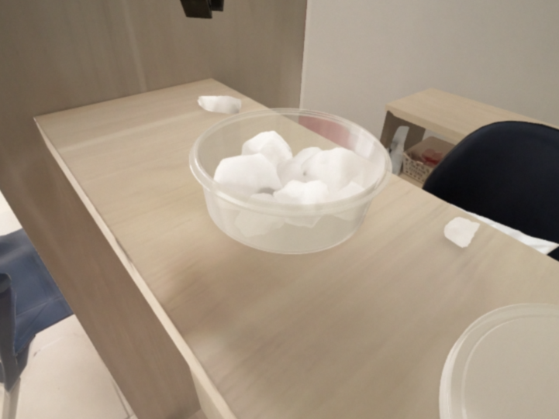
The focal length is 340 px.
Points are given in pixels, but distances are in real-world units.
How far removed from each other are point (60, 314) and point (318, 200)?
85.6 cm

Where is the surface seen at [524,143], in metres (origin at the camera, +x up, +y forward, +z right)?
(0.142, 0.730, 0.528)

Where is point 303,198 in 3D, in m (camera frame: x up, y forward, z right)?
(0.008, 0.237, 0.017)

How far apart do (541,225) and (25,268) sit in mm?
1263

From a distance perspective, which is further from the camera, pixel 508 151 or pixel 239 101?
pixel 508 151

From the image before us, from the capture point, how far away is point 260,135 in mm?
313

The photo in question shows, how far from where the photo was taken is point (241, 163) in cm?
26.2

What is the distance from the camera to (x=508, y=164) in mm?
757

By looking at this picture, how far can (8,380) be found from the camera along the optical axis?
775 millimetres

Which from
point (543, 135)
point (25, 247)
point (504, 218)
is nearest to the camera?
point (543, 135)

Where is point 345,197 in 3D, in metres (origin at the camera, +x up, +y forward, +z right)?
(0.010, 0.261, 0.051)

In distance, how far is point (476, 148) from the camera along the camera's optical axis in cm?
80.3

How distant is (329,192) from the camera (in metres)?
0.248

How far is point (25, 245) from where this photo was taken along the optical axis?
1.018 meters

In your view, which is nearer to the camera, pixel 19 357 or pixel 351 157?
pixel 351 157

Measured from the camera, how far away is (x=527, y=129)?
2.380ft

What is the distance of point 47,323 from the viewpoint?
0.815 metres

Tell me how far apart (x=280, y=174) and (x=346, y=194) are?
0.057 meters

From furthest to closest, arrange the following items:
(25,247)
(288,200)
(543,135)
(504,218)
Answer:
(25,247)
(504,218)
(543,135)
(288,200)

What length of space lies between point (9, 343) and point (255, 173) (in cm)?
79.3

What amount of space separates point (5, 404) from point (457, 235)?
106.4 centimetres

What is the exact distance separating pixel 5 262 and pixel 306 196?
1077 mm

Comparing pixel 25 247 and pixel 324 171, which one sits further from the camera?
pixel 25 247
